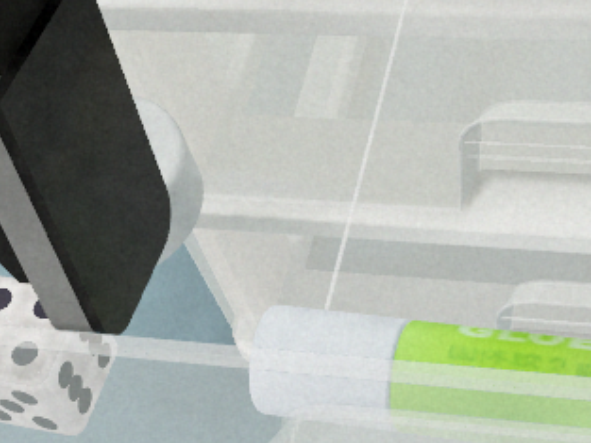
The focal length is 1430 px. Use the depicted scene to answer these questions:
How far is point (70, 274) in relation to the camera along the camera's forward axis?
0.509 feet

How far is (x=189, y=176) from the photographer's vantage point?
21.3 centimetres

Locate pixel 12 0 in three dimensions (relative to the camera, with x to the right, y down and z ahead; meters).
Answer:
(-0.028, -0.022, 0.143)

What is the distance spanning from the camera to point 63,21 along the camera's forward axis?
14.9 cm

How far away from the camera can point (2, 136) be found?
142 millimetres

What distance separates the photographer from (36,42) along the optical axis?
5.69 inches

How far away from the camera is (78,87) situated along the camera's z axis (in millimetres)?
153

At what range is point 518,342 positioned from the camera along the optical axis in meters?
0.176

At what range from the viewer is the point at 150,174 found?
17.0cm

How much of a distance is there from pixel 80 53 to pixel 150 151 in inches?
0.80

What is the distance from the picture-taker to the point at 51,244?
15.2 centimetres

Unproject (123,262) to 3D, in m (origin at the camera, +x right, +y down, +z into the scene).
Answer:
(-0.020, 0.005, 0.165)

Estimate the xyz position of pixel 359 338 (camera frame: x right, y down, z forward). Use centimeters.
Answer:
(0.8, 1.5, 18.1)
